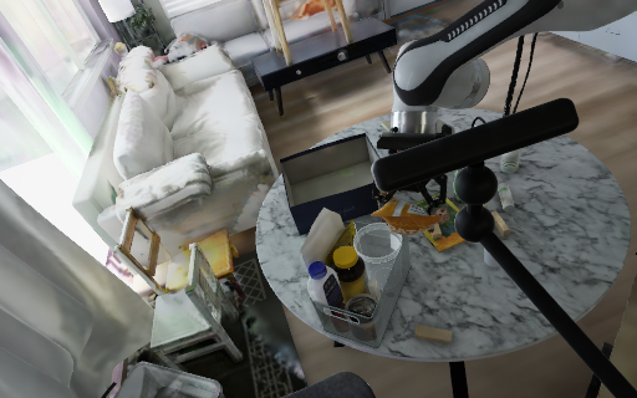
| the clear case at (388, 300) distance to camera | 85.8 centimetres |
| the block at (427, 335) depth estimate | 82.6 centimetres |
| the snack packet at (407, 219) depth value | 72.9 centimetres |
